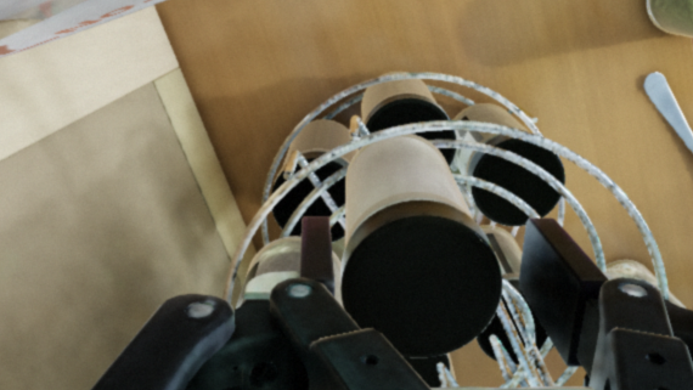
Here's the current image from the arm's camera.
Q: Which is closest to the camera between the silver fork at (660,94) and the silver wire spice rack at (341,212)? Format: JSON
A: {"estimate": "silver wire spice rack"}
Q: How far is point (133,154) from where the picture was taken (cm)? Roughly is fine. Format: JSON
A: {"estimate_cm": 30}
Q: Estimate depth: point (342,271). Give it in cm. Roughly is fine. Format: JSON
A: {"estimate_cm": 18}
